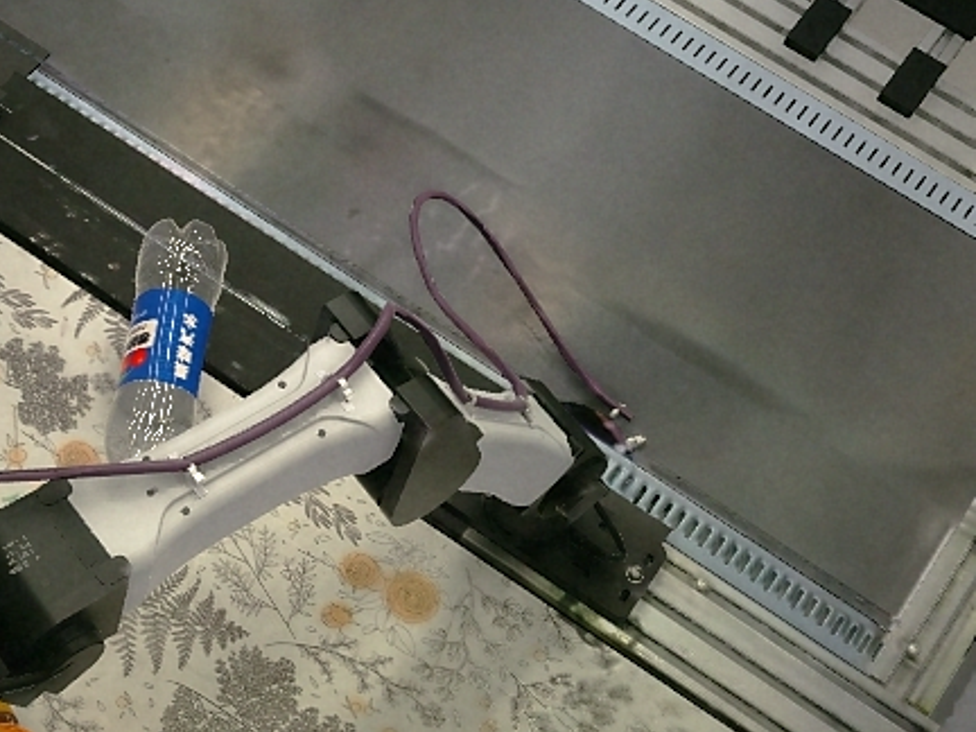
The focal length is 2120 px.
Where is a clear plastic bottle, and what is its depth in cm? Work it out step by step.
Location: (172, 285)
Opposite edges: (129, 336), (205, 351)
Apparent size = sqrt((205 - 129)^2 + (351 - 336)^2) = 77 px
True size ≈ 5.5 cm
Distance = focal length * true size / apparent size = 2120 * 5.5 / 77 = 151.4 cm
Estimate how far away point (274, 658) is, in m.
1.453
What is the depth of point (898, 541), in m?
1.547
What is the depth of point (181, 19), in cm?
172.9
